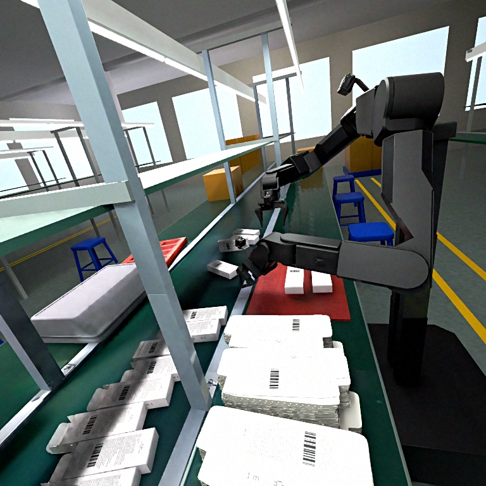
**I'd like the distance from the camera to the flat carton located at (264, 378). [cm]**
About 43.2 cm

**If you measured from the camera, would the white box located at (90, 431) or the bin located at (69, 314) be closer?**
The white box

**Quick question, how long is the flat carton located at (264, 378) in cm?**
About 22.4 cm

